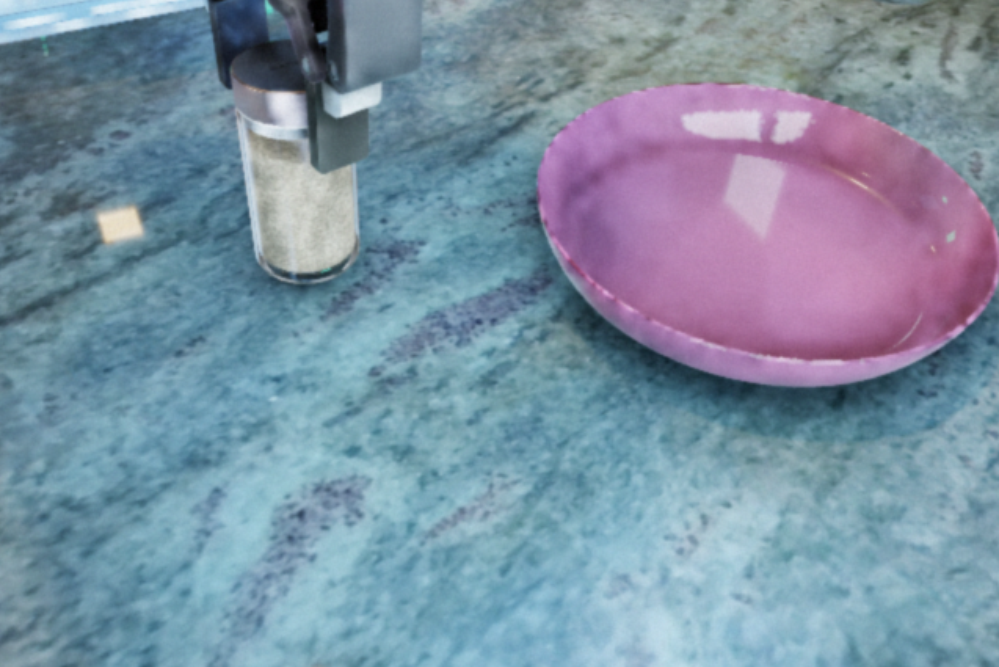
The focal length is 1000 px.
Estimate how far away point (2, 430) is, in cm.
35.4
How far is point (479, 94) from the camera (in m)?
0.524
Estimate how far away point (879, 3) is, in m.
0.605
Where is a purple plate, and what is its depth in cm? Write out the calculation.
Location: (822, 295)
Endpoints: (536, 190), (997, 282)
Apparent size = sqrt((997 - 536)^2 + (282 - 190)^2) = 470 px
Physical size: about 18.3 cm
Distance = focal length * physical size / apparent size = 1000 * 18.3 / 470 = 38.9 cm
